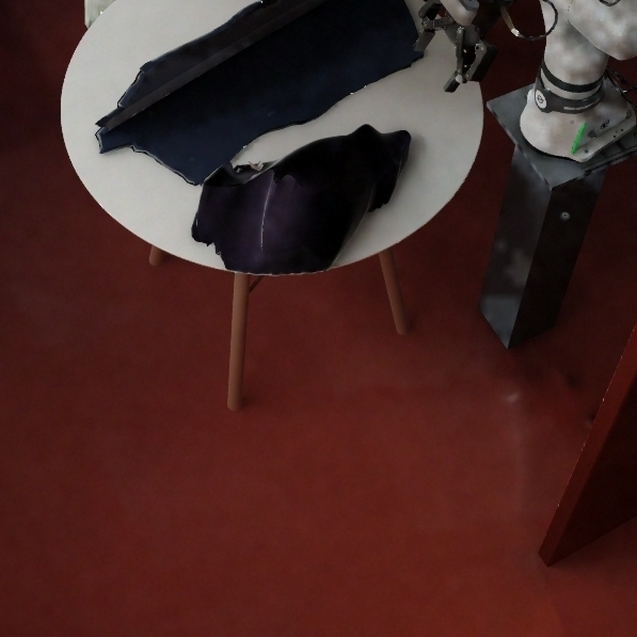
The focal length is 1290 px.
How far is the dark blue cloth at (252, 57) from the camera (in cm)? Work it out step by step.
Physical size ≈ 24.0 cm
Endpoints: (230, 18), (292, 125)
Size in the image = √((292 − 230)² + (125 − 18)²) = 124 px
Depth = focal length × physical size ÷ size in the image = 1290 × 24.0 ÷ 124 = 249.7 cm
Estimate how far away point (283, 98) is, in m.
2.466
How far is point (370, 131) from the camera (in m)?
2.330
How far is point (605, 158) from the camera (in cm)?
242.2
